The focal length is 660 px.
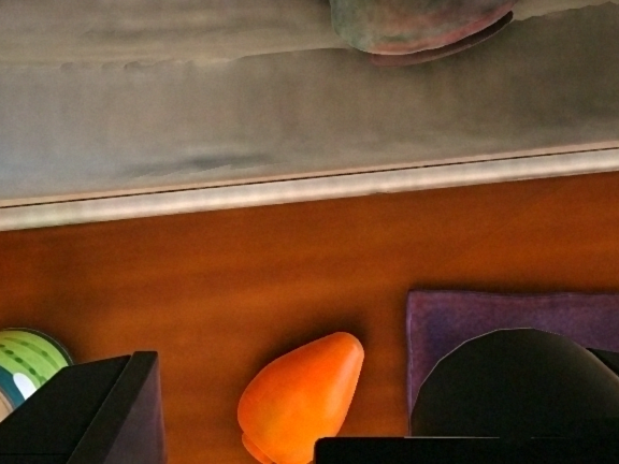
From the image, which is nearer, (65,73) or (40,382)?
(65,73)

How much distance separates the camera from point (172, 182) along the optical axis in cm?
15.5

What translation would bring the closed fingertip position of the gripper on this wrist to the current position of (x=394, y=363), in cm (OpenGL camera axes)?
(2.4, -2.0, -15.0)

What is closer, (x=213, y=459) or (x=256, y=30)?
(x=256, y=30)

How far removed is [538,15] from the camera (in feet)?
0.464

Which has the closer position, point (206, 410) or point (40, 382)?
point (40, 382)

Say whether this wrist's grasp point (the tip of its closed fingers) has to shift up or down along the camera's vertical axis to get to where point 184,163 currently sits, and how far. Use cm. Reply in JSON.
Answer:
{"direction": "up", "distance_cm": 4.4}

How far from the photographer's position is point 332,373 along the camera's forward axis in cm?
21.7

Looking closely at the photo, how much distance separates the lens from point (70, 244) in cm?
23.5

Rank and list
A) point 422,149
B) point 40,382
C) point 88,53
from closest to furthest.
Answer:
point 88,53, point 422,149, point 40,382

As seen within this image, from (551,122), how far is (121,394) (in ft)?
0.364

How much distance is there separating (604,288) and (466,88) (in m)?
0.132

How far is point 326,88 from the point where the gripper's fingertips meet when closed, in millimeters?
85

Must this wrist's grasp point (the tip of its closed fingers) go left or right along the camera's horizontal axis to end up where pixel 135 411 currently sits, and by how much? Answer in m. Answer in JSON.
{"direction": "left", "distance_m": 0.026}

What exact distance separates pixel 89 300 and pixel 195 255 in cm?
4.2

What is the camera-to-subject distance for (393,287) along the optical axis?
242 mm

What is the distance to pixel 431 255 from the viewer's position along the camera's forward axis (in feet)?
0.795

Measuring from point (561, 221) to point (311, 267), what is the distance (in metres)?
0.092

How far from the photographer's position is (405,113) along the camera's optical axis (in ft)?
0.498

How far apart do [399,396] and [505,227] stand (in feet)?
0.238

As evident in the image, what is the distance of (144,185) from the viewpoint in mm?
153

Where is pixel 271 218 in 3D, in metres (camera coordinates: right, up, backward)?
(-0.014, 0.005, -0.238)

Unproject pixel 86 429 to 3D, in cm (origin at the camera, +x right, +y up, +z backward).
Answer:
(-2.2, -2.0, -6.6)

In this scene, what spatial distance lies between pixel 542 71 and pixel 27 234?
7.05 inches

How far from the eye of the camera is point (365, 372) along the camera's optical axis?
0.243 metres

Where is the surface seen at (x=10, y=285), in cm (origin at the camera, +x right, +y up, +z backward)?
(-10.8, -1.9, -23.4)

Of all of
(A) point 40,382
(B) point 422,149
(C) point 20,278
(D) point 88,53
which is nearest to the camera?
(D) point 88,53
